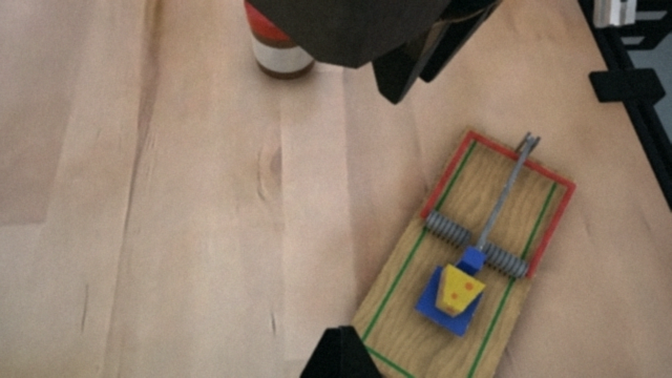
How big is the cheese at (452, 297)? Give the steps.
Real span ≈ 2.2 cm
Edges: (444, 311), (466, 274)
Span in pixels = √((466 − 444)² + (311 − 274)²) = 43 px
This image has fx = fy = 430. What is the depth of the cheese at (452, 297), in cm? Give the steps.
Distance = focal length × real span ÷ span in pixels = 430 × 2.2 ÷ 43 = 22.0 cm
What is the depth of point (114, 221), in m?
0.257
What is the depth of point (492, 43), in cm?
33.1
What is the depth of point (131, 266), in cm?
24.6
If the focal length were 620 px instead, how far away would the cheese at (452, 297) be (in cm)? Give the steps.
Distance = focal length × real span ÷ span in pixels = 620 × 2.2 ÷ 43 = 31.7 cm
